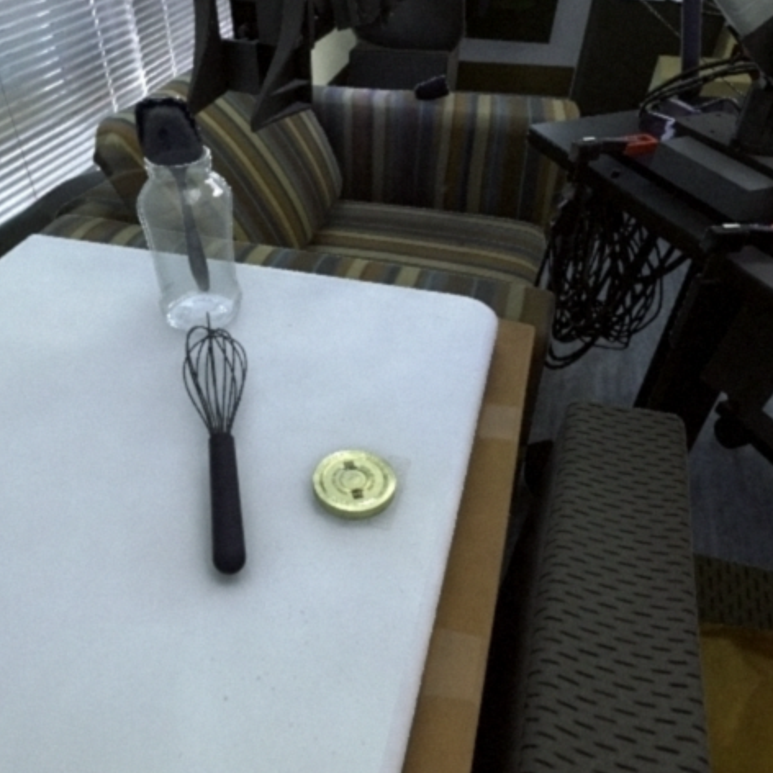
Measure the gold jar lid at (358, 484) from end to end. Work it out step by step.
True span ~ 6.5 cm
Opposite edges: (312, 484), (396, 484)
Span in pixels = 396 - 312 = 84 px
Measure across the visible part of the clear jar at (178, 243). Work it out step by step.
True span ~ 8.2 cm
Opposite edges: (149, 249), (232, 233)
Span in pixels = sqrt((232 - 149)**2 + (249 - 233)**2) = 85 px
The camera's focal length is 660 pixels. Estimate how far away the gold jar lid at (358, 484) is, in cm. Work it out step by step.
Distance from the camera = focal length * true span / span in pixels = 660 * 6.5 / 84 = 51.1 cm
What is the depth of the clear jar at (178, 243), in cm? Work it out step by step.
Distance from the camera = focal length * true span / span in pixels = 660 * 8.2 / 85 = 63.7 cm
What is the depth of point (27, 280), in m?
0.784
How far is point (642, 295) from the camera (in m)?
0.894
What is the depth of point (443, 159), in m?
1.376
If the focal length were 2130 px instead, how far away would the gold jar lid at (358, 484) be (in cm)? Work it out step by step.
Distance from the camera = focal length * true span / span in pixels = 2130 * 6.5 / 84 = 164.8 cm
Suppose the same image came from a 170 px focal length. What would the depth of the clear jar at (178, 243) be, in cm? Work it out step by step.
Distance from the camera = focal length * true span / span in pixels = 170 * 8.2 / 85 = 16.4 cm
